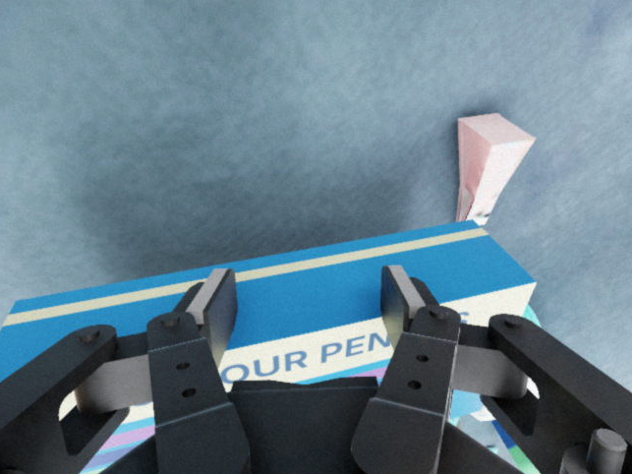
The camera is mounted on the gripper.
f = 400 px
distance from camera to the pink block seen at x=485, y=160 ... 8.4 inches
the spot at x=265, y=436 or the spot at x=51, y=325 farther away ... The spot at x=51, y=325
the spot at x=463, y=441 depth from viewpoint ... 2.6 inches
